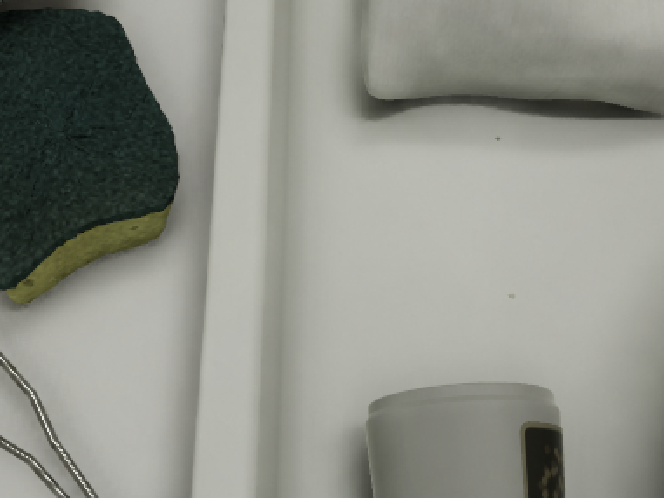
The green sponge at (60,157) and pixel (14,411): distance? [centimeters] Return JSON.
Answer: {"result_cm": 6.1}
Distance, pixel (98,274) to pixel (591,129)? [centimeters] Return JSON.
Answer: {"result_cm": 14.4}
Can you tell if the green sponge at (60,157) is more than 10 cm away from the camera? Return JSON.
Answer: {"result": true}
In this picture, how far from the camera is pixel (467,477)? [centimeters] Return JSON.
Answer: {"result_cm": 14.7}
